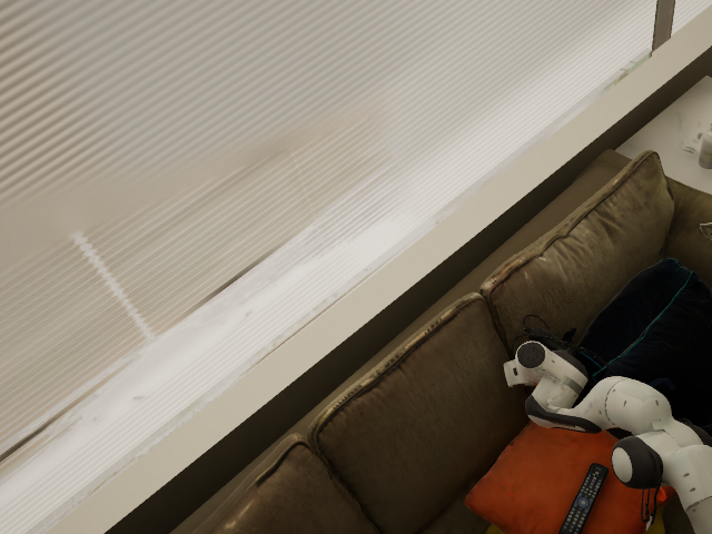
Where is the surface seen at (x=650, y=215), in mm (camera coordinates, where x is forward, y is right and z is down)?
(2344, 857, -151)

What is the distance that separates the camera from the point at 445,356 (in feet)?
7.008

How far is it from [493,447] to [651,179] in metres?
0.910

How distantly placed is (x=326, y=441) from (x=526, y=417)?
650 millimetres

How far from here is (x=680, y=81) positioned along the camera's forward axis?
3.000 metres

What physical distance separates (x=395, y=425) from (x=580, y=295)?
2.124 ft

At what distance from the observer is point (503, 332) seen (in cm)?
224.6

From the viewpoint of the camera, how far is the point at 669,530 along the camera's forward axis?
7.062ft

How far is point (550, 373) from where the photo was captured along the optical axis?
196.3 cm

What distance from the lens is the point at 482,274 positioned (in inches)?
95.06

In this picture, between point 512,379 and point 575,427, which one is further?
point 512,379

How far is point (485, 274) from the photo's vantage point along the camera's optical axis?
94.97 inches

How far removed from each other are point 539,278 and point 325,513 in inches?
33.59

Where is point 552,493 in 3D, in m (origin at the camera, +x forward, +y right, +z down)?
(2.042, 0.498, 0.574)

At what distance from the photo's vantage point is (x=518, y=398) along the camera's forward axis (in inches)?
90.49

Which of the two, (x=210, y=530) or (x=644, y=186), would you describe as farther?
(x=644, y=186)

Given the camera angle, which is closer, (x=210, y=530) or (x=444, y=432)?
(x=210, y=530)
